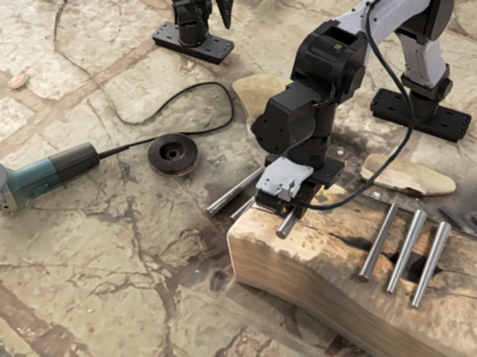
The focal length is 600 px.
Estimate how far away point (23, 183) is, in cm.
113.8
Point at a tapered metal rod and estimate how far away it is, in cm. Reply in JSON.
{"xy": [292, 220], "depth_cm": 90.2}
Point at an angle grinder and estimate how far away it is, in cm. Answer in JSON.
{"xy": [66, 167], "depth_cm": 117.0}
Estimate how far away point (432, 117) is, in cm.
123.0
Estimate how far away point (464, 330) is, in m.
0.820
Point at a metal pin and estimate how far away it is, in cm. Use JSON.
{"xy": [444, 211], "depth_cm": 110.9}
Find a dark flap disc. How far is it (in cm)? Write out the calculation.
Location: (183, 160)
Edge pixels: (146, 152), (197, 152)
Span in pixels = 197 - 146 = 51 px
Real span ≈ 10.6 cm
Depth = focal length * real span / span in pixels = 600 * 10.6 / 51 = 124.7 cm
